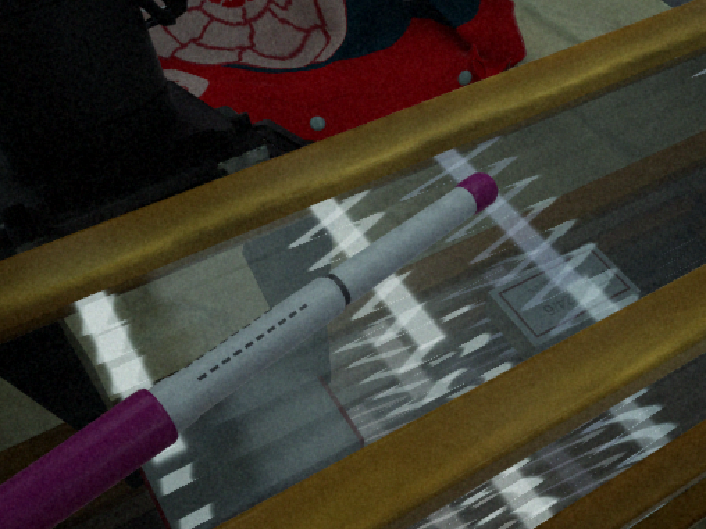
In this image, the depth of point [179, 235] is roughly 0.20 m.
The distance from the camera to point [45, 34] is 0.24 m.
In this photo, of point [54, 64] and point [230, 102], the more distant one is point [230, 102].
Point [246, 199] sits 0.21 m from the camera.
